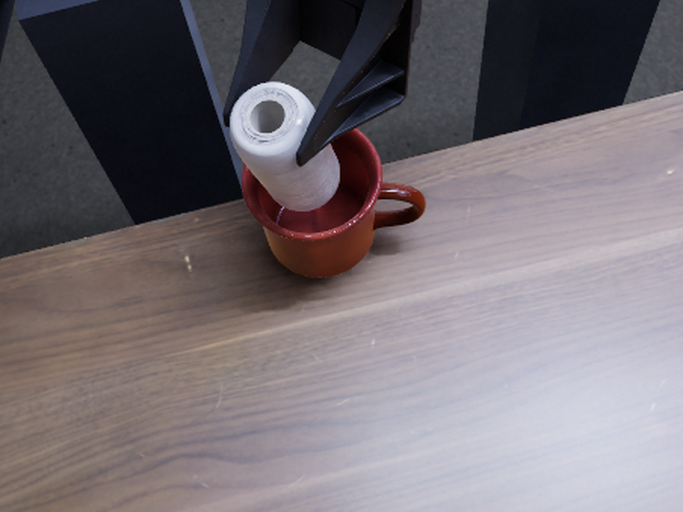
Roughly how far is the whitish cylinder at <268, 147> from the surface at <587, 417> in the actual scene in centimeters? 28.1 centimeters
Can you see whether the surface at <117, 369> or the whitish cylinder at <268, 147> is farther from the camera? the surface at <117, 369>
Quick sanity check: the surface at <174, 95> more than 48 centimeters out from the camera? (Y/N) Y
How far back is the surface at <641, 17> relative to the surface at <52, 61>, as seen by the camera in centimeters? 18.4 centimeters
